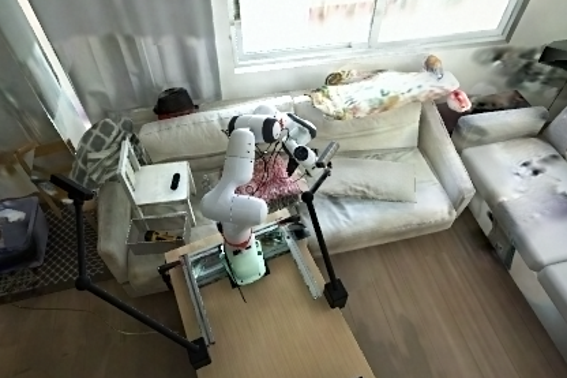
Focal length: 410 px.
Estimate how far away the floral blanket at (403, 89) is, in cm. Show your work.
Physical size ≈ 95.3 cm
Edges: (310, 98), (459, 85)
Apparent size = sqrt((459 - 310)^2 + (98 - 85)^2) = 150 px
Depth = focal length * physical size / apparent size = 410 * 95.3 / 150 = 260.5 cm
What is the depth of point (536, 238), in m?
2.229
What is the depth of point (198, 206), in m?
2.460
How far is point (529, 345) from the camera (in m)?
2.253
